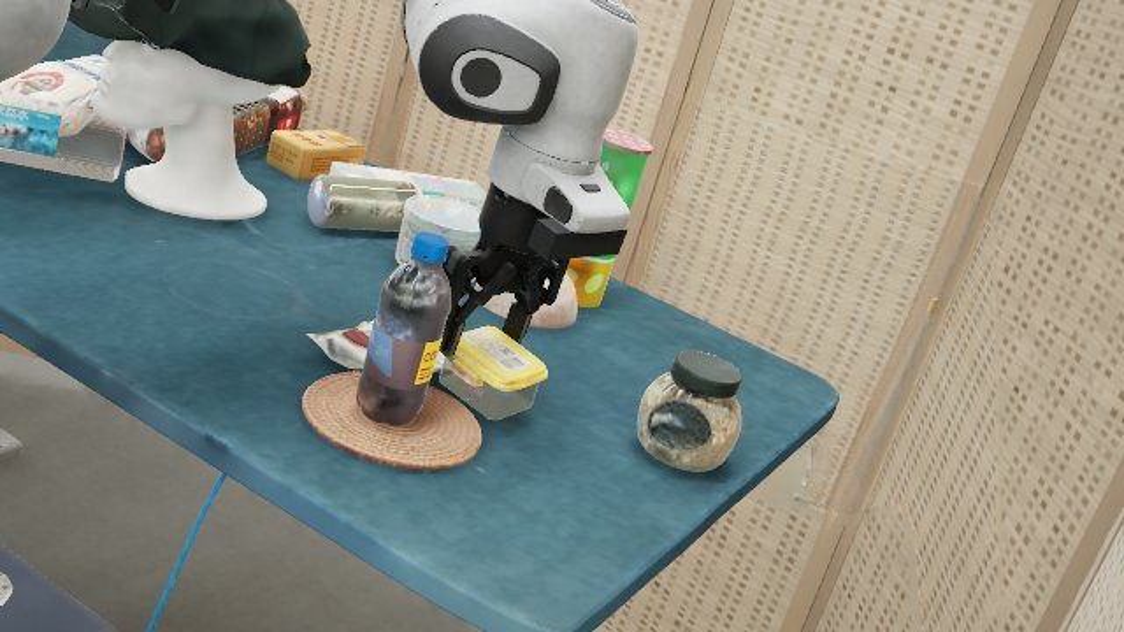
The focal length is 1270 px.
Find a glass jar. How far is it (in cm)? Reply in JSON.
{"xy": [678, 434], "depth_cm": 114.5}
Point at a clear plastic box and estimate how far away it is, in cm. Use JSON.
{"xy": [499, 409], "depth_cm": 112.9}
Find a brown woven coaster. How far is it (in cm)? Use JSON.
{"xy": [422, 441], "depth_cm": 106.8}
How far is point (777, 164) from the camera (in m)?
1.71
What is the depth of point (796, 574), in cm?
176.8
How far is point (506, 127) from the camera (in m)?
1.07
